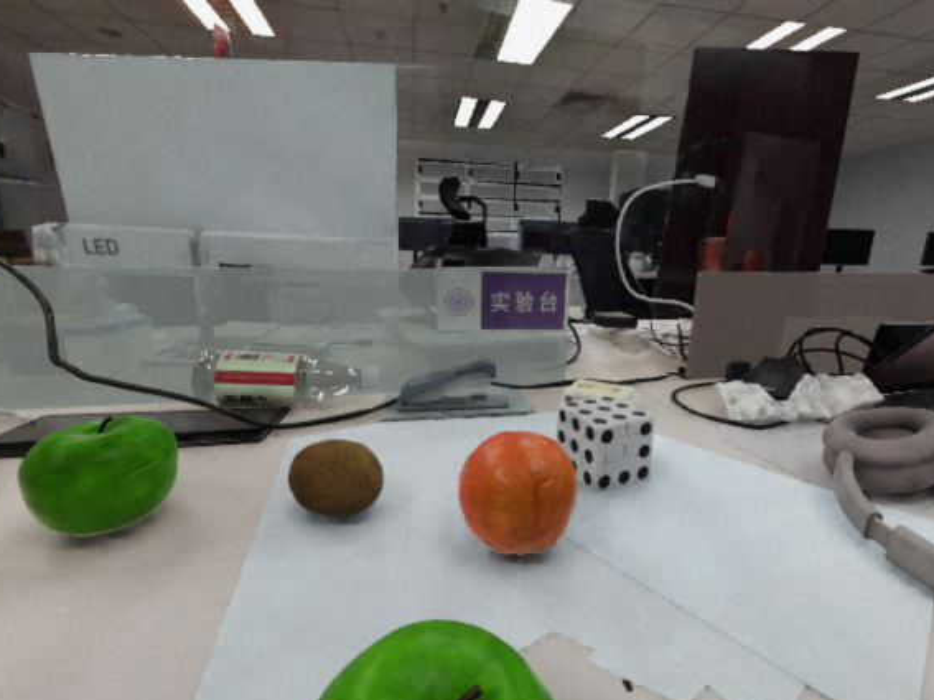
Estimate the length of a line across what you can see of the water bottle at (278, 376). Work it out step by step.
Real span ≈ 6.4 cm
Edge pixels: (277, 406), (279, 352)
Span in the image = √((279 − 277)² + (406 − 352)²) = 54 px
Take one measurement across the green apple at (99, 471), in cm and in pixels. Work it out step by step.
Real span ≈ 7.8 cm
Edge pixels: (87, 421), (114, 530)
Span in the image = √((114 − 87)² + (530 − 421)²) = 112 px
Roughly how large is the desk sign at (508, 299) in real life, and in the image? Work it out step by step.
Real span ≈ 17.8 cm
Edge pixels: (436, 299), (566, 299)
Span in the image = 566 − 436 = 130 px
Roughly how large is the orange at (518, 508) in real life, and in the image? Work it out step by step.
Real span ≈ 7.3 cm
Edge pixels: (518, 431), (518, 555)
Span in the image = 555 − 431 = 124 px
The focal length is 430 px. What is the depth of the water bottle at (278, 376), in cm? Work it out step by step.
Depth = focal length × real span / span in the image = 430 × 6.4 / 54 = 51.0 cm
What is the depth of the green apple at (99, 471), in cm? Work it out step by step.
Depth = focal length × real span / span in the image = 430 × 7.8 / 112 = 29.9 cm
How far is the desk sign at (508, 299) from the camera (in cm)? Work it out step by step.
Depth = focal length × real span / span in the image = 430 × 17.8 / 130 = 58.9 cm
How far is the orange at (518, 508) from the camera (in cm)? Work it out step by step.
Depth = focal length × real span / span in the image = 430 × 7.3 / 124 = 25.3 cm
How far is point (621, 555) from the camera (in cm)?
27.7
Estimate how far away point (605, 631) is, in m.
0.222
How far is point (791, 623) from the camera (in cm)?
22.8
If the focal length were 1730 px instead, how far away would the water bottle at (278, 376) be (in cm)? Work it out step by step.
Depth = focal length × real span / span in the image = 1730 × 6.4 / 54 = 205.0 cm
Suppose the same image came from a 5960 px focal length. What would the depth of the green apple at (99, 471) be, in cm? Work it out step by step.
Depth = focal length × real span / span in the image = 5960 × 7.8 / 112 = 415.1 cm
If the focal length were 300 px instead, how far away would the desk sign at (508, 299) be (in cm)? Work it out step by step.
Depth = focal length × real span / span in the image = 300 × 17.8 / 130 = 41.1 cm
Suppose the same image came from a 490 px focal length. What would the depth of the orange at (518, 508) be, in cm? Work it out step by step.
Depth = focal length × real span / span in the image = 490 × 7.3 / 124 = 28.8 cm
